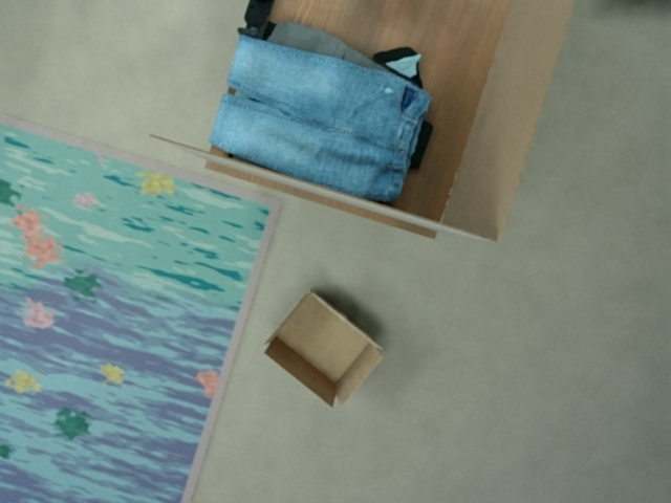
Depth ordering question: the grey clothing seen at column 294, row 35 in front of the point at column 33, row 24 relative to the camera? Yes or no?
yes

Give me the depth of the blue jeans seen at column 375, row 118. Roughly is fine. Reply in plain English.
Seen from the camera, the blue jeans seen at column 375, row 118 lie at a depth of 7 ft.

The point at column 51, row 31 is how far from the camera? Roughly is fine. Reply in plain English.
The distance between the lens and the point at column 51, row 31 is 10 ft.

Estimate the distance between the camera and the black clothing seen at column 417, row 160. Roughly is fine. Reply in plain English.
Along the camera's viewing axis, the black clothing seen at column 417, row 160 is 8 ft out.

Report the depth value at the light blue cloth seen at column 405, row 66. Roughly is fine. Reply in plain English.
From where the picture was taken, the light blue cloth seen at column 405, row 66 is about 7 ft away.

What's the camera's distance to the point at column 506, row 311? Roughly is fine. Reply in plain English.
Looking through the camera, the point at column 506, row 311 is about 10 ft away.

